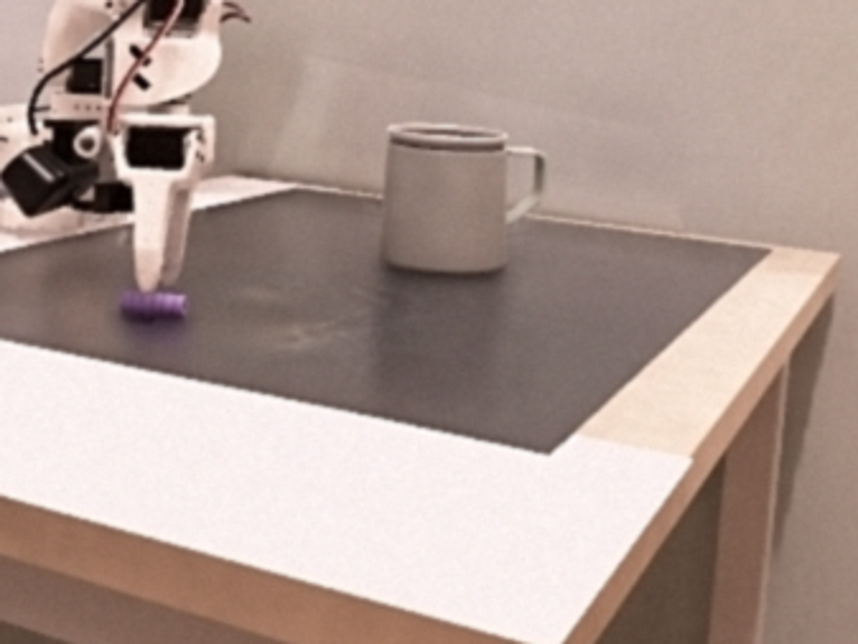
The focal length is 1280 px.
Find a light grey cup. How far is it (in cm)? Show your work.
Location: (434, 207)
Edges: (382, 195), (535, 206)
Size in pixels = √((535 − 382)² + (206 − 195)²) = 153 px
Actual size ≈ 11.3 cm
Depth = focal length × actual size ÷ size in pixels = 1280 × 11.3 ÷ 153 = 94.5 cm
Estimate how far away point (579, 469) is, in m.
0.529
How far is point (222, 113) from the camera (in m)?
1.325
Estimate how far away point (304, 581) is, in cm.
41.7
